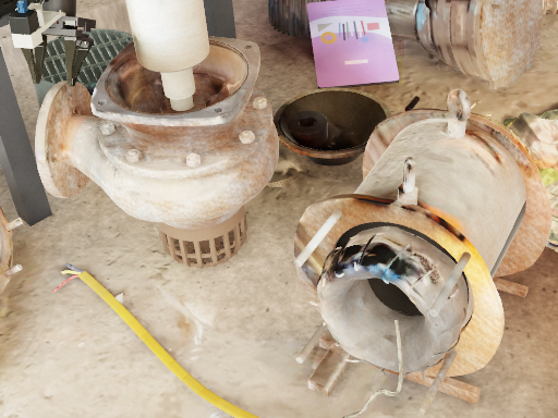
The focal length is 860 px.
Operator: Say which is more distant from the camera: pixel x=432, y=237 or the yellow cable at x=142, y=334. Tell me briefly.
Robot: The yellow cable at x=142, y=334.
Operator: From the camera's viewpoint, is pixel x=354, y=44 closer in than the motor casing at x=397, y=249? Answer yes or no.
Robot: no
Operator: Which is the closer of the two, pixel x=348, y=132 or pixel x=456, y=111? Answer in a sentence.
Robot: The nearer one is pixel x=456, y=111.
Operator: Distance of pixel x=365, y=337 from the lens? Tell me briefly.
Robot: Estimated at 3.7ft.
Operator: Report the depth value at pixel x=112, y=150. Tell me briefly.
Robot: About 4.1ft from the camera.
